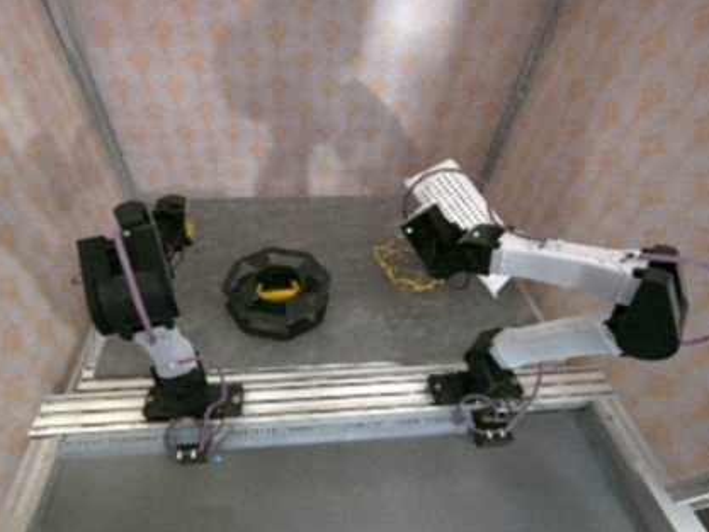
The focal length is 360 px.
Prompt: In the real world, how wide is the black cable reel?
Response: 261 mm.

Prompt: What is the depth value of the black cable reel?
Response: 956 mm.

